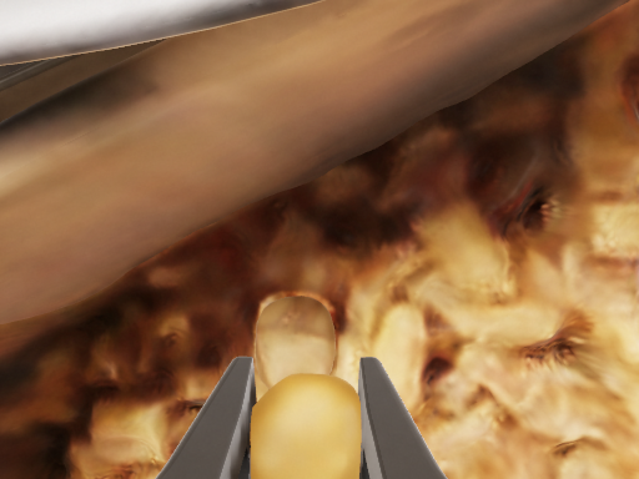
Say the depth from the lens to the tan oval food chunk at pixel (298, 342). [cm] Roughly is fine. 20
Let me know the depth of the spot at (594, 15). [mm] 170
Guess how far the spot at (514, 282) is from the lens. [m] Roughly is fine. 0.19
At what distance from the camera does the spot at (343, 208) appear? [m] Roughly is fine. 0.21
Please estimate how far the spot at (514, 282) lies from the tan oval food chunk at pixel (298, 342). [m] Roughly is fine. 0.06
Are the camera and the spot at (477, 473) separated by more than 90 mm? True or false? true
